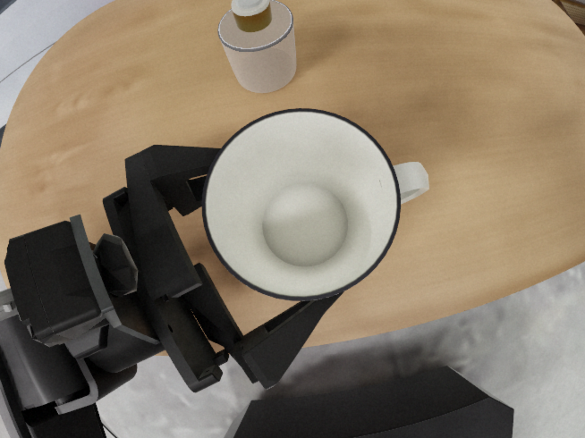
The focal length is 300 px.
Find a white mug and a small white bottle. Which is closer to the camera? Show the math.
White mug: pixel (297, 187), depth ≈ 20.9 cm
Small white bottle: pixel (265, 56), depth ≈ 23.6 cm
Compare the depths: 20.9 < 23.6
Closer: white mug
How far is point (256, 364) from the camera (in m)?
0.109
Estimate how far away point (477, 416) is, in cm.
38.9
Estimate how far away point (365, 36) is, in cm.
31.4
